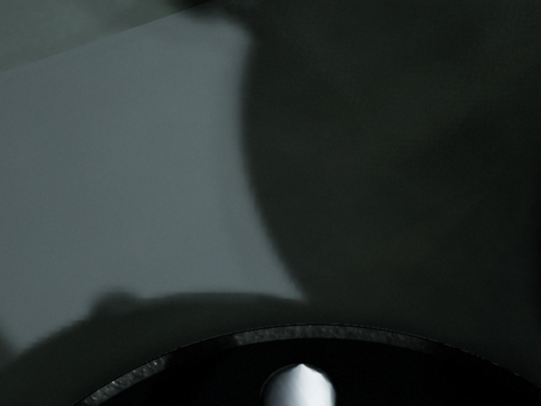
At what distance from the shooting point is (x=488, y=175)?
0.781 ft

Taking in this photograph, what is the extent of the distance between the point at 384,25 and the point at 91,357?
14.3cm

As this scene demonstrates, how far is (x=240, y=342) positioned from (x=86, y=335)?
2.37 inches

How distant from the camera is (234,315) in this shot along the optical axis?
0.226 m

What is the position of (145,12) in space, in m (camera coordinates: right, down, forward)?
(-0.042, -0.063, 0.252)

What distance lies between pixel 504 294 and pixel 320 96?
0.085m

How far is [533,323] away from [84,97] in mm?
158

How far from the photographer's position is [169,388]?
7.65 inches

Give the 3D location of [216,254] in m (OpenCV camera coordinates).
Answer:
(-0.017, 0.016, 0.231)

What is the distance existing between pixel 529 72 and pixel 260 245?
0.107m

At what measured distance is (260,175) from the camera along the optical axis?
0.239 meters

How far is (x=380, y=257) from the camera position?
0.756 feet

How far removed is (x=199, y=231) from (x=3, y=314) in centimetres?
6.3

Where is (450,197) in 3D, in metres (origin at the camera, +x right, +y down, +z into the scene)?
(0.057, -0.002, 0.236)

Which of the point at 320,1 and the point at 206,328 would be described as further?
the point at 320,1

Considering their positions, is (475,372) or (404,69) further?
(404,69)

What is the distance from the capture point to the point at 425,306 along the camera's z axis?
8.90 inches

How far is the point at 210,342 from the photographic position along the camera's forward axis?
0.186 m

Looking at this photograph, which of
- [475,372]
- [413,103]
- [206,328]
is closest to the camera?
[475,372]

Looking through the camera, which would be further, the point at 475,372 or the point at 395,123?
the point at 395,123

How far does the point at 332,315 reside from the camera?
226mm

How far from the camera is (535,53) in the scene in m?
0.250

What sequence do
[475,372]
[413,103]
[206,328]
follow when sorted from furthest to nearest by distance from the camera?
[413,103], [206,328], [475,372]
